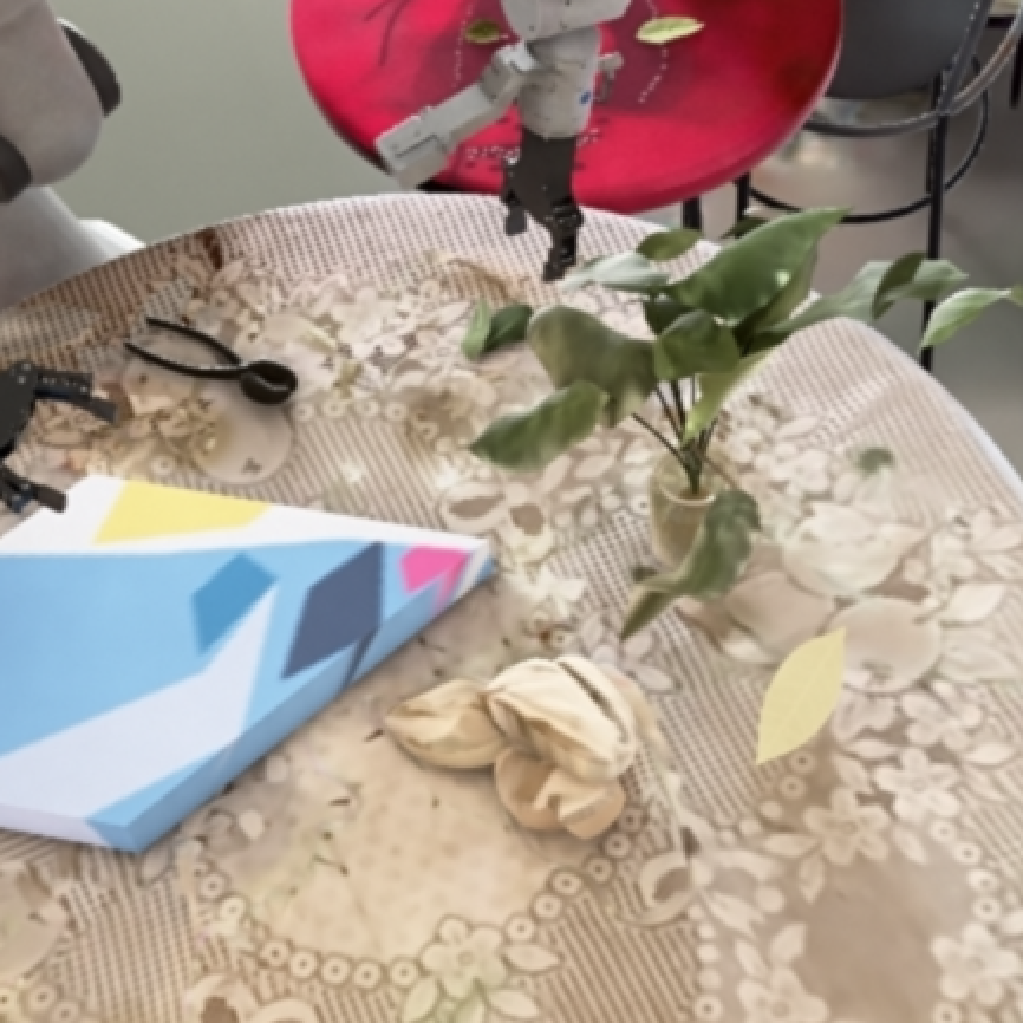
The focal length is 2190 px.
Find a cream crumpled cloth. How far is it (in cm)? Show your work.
Position in the image: (546, 714)
Endpoints: (494, 774), (570, 657)
Span in pixels = √((570 − 494)² + (774 − 657)²) = 140 px
Real span ≈ 10.8 cm
Depth = focal length × real span / span in pixels = 2190 × 10.8 / 140 = 168.9 cm
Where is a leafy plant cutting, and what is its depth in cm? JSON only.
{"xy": [754, 296], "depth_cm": 150.1}
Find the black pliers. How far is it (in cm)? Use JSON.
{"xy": [253, 383], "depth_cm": 183.2}
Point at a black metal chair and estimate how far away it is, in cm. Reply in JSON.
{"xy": [920, 22], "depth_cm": 252.7}
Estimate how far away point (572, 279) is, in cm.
172.0
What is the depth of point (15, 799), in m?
1.603
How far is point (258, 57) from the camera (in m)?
3.202
